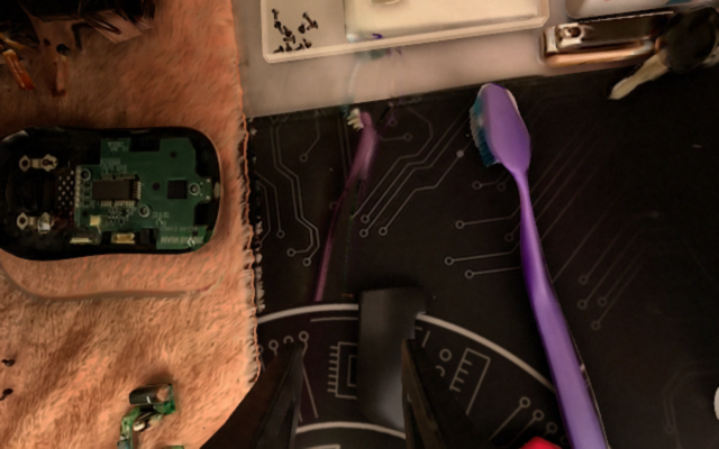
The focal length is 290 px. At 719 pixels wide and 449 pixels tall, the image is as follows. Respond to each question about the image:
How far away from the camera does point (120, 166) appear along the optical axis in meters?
0.124

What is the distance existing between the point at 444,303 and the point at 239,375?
0.297 feet

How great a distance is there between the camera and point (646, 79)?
118 millimetres

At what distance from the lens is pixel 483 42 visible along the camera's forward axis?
5.11 inches

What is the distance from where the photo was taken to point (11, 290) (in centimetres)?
13.4

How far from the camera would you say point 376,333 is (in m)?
0.118

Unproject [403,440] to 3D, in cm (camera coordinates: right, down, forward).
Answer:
(1.9, 9.0, 12.2)

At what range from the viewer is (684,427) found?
0.115 metres

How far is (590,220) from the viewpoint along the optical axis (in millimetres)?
121

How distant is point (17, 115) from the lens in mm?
139

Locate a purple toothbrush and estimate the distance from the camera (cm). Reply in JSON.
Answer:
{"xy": [493, 131], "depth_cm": 10.8}

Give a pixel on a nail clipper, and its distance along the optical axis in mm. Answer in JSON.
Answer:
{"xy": [579, 46], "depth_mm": 118}

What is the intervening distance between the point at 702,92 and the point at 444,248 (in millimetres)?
124

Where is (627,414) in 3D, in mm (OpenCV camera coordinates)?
(107, 76, 117)

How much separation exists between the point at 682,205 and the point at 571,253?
0.048 m

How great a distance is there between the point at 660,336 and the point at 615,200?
0.057 metres
